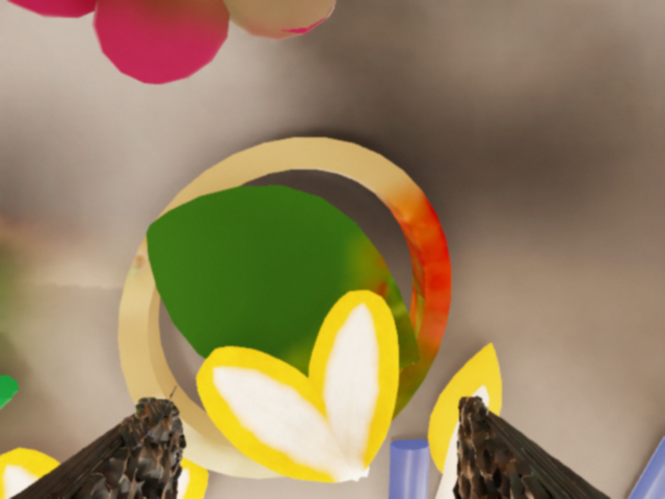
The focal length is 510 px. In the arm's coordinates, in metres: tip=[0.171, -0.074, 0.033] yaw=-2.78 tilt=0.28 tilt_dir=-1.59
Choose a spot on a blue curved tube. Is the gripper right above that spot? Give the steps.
Blue curved tube: at (407, 473)
Spot straight below the gripper: (305, 359)
Offset right in the image: about 0.030 m
Offset up in the image: about -0.039 m
Image right, in the arm's axes = (cos(yaw), sin(yaw)) = (cos(-2.78), sin(-2.78)) = (-0.935, -0.354)
Image up, in the arm's axes = (-sin(yaw), cos(yaw)) = (0.354, -0.935)
Move = offset right * image right + offset up * image up = 0.030 * (-0.935, -0.354) + (-0.039) * (0.354, -0.935) = (-0.042, 0.026) m
Target = tip + move = (0.171, -0.074) + (-0.042, 0.026) = (0.129, -0.048) m
Distance to move = sqrt((-0.042)^2 + 0.026^2) = 0.049 m
Lined up (within 0.02 m)? 0.049 >= 0.02, so no
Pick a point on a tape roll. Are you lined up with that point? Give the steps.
Tape roll: at (426, 311)
Spot straight below the gripper: (305, 359)
Offset right in the image: about 0.031 m
Offset up in the image: about 0.012 m
Image right, in the arm's axes = (cos(yaw), sin(yaw)) = (cos(-2.78), sin(-2.78)) = (-0.935, -0.354)
Image up, in the arm's axes = (-sin(yaw), cos(yaw)) = (0.354, -0.935)
Move = offset right * image right + offset up * image up = 0.031 * (-0.935, -0.354) + 0.012 * (0.354, -0.935) = (-0.025, -0.022) m
Target = tip + move = (0.171, -0.074) + (-0.025, -0.022) = (0.146, -0.096) m
Distance to move = sqrt((-0.025)^2 + (-0.022)^2) = 0.033 m
Lined up (within 0.02 m)? 0.033 >= 0.02, so no
